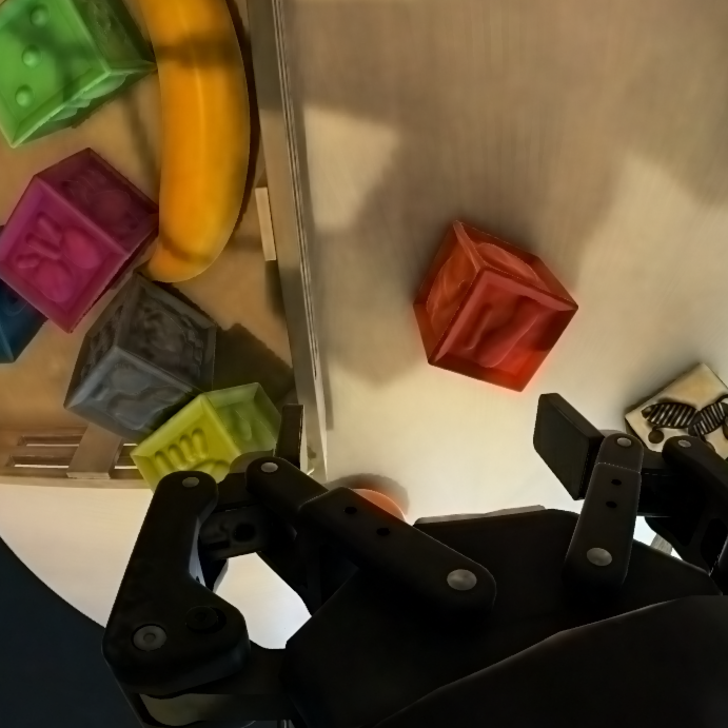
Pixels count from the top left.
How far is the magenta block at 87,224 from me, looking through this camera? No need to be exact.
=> About 17 cm
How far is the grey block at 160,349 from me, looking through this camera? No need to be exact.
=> About 21 cm
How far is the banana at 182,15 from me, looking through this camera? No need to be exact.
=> About 14 cm
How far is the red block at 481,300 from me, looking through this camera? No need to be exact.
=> About 21 cm
